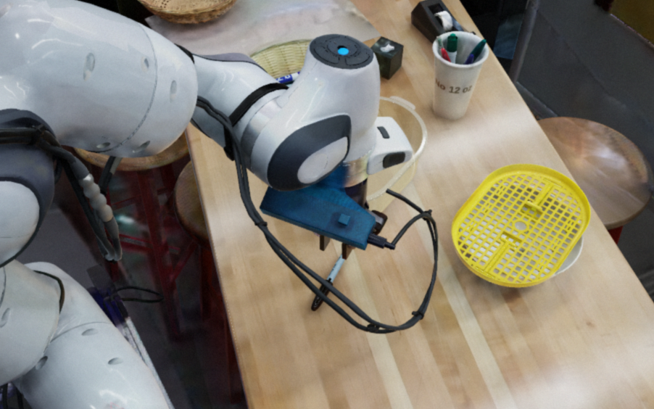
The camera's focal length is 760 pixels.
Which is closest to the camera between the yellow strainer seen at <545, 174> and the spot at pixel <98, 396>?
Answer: The yellow strainer seen at <545, 174> and the spot at pixel <98, 396> differ in depth, and the closer of them is the spot at pixel <98, 396>.
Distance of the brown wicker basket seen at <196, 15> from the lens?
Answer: Relative to the camera, the brown wicker basket seen at <196, 15> sits at a depth of 57 in.
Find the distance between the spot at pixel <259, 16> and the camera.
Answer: From the lens, the spot at pixel <259, 16> is about 60 in away.
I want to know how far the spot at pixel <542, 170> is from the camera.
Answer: The spot at pixel <542, 170> is at a depth of 45 in.
